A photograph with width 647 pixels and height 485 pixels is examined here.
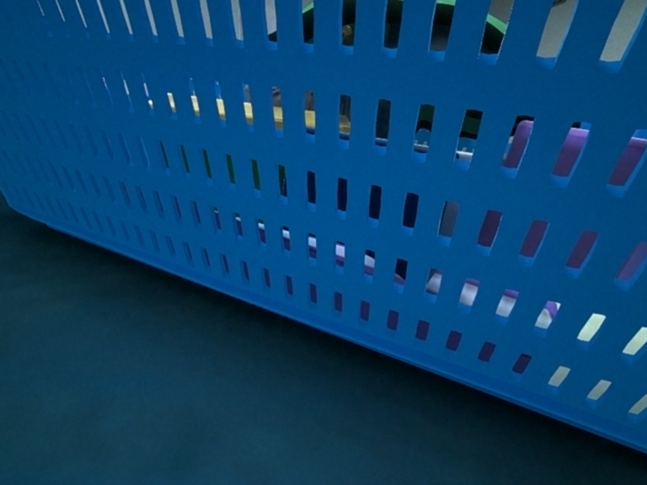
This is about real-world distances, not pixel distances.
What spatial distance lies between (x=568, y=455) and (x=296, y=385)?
0.07 meters

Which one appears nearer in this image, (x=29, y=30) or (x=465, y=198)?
(x=465, y=198)

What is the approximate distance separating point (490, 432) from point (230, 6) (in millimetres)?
113

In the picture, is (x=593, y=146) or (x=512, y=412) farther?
(x=512, y=412)

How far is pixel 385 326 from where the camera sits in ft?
0.28

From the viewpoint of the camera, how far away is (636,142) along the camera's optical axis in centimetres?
8.2

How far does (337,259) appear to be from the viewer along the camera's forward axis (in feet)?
0.28

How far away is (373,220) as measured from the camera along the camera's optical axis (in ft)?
0.24

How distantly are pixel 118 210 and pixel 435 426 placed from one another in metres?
0.12

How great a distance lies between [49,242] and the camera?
15.3cm

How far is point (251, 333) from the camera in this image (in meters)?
0.11

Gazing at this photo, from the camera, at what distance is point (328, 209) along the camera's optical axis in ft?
0.25

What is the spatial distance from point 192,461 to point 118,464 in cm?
1.4

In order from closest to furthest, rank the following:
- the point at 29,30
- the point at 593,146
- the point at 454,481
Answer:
the point at 593,146
the point at 454,481
the point at 29,30

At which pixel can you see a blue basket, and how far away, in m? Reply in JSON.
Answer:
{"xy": [33, 115], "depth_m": 0.110}

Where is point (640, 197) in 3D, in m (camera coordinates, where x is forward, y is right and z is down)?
(0.049, 0.048, -0.007)

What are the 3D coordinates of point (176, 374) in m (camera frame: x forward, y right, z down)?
(0.089, -0.040, 0.036)

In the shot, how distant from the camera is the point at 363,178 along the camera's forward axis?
0.223ft
